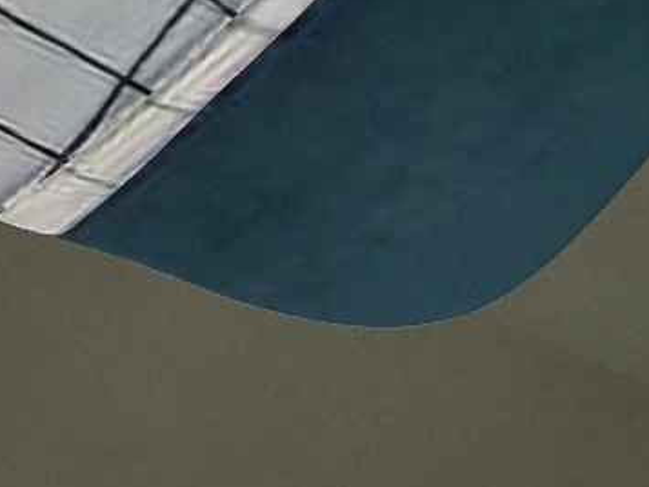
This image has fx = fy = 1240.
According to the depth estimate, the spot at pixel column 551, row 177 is 38.7 cm from the camera.
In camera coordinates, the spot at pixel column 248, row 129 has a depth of 37.4 cm.
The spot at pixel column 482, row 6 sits 34.3 cm from the camera.
